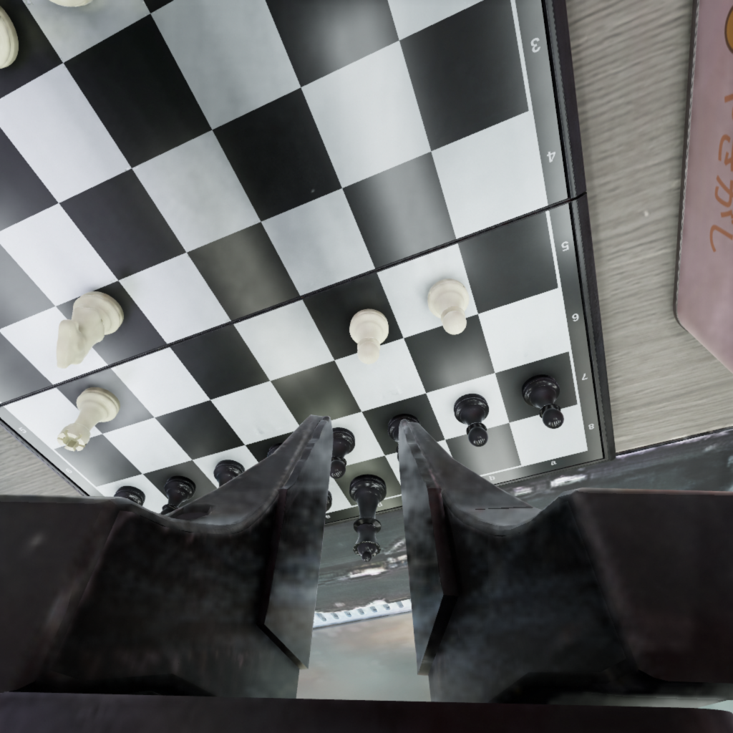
Input: which is deeper the black chess queen @ (368,487) or point (429,253)
Return JSON.
Output: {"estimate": "black chess queen @ (368,487)"}
Input: Which is farther out, the black chess pawn @ (535,391) or point (242,448)? Return JSON.
Output: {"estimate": "point (242,448)"}
Input: is the white chess pawn @ (374,326) more distant from the lens than point (263,122)
Return JSON.
Output: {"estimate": true}
Input: For this image, determine the depth of point (224,257). I need it in cm. Return JSON.
Output: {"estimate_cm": 17.1}
Input: Judging by depth only, is point (204,258) nearer to the viewer than point (183,52)? Return JSON.
Output: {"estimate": false}
Input: Tell me the distance from the camera to point (62,232). I need it in cm. Return JSON.
Output: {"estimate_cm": 16.7}
